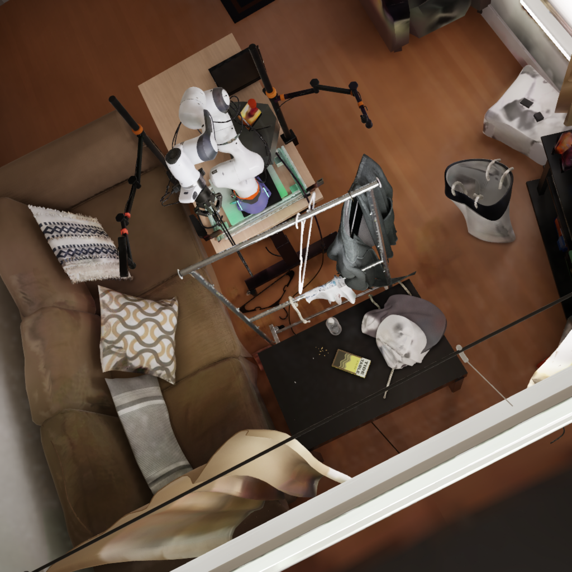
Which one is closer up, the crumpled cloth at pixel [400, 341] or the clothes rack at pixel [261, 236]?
the clothes rack
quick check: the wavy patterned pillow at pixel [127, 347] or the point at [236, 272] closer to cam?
the wavy patterned pillow at pixel [127, 347]
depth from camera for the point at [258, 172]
2.90 m
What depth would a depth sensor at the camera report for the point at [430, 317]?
3.17 m
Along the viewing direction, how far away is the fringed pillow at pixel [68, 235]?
3.42 m
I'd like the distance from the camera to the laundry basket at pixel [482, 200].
3.74 m
